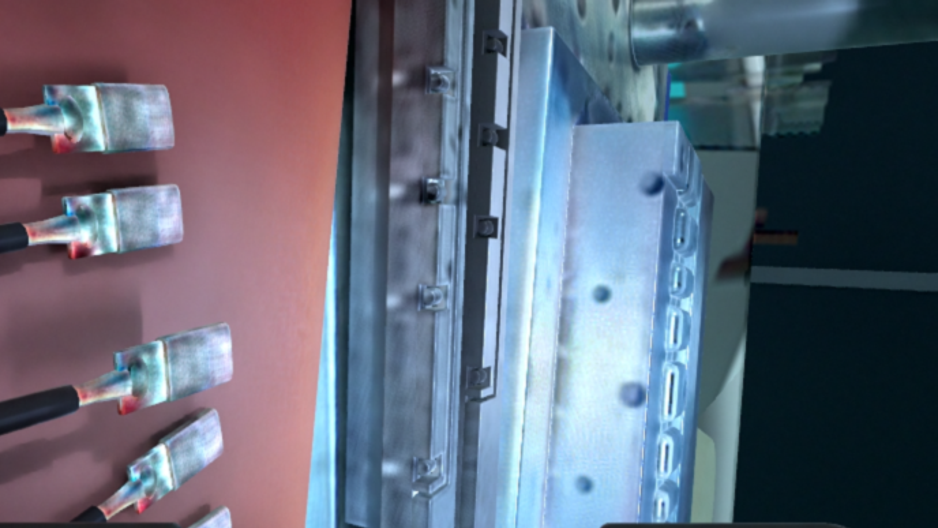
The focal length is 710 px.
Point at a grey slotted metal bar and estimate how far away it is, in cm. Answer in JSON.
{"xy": [434, 150], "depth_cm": 13.4}
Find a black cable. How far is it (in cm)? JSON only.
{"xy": [149, 108], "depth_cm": 9.0}
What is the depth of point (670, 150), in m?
0.22
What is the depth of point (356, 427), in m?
0.15
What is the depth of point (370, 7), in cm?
14.1
